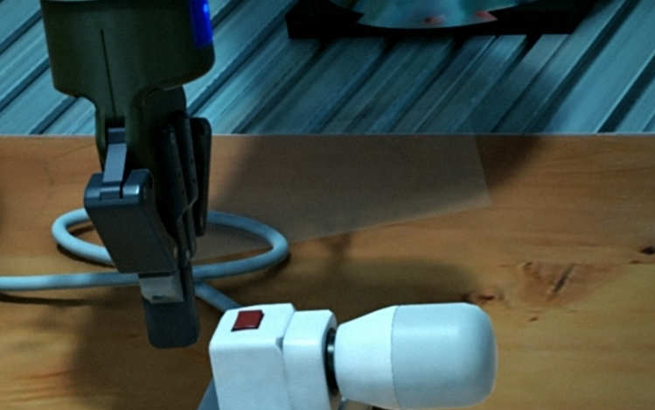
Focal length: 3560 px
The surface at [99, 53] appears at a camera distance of 1.58 meters.
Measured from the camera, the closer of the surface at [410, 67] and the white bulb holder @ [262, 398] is the white bulb holder @ [262, 398].
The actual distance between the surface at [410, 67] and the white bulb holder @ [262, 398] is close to 0.54 meters.
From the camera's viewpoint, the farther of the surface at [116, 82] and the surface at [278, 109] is the surface at [278, 109].
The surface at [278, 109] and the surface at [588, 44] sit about 0.19 meters from each other.
